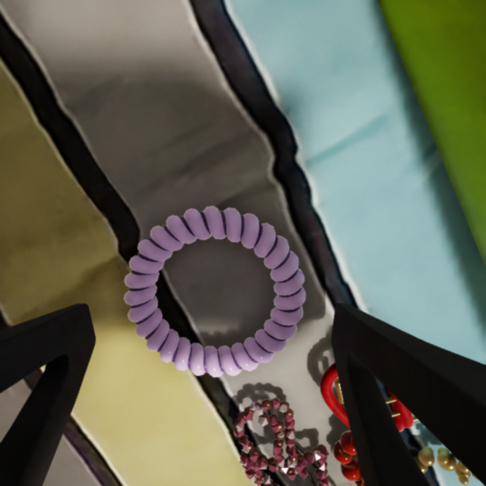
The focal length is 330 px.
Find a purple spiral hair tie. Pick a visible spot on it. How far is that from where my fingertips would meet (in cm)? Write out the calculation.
Where the fingertips would meet: pixel (212, 321), depth ≈ 9.7 cm
Purple spiral hair tie: pixel (269, 340), depth ≈ 10.0 cm
Forward = object depth − fingertip depth = 10.0 − 9.7 = 0.3 cm
Right of the fingertips ≈ 1.7 cm
Down from the fingertips ≈ 0.6 cm
Total distance = √(forward² + right² + down²) = √(0.3² + 1.7² + 0.6²) = 1.8 cm
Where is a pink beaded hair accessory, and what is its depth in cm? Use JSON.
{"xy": [247, 459], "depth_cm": 11.4}
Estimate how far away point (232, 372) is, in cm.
10.2
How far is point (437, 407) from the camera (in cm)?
4.8
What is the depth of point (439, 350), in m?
0.057
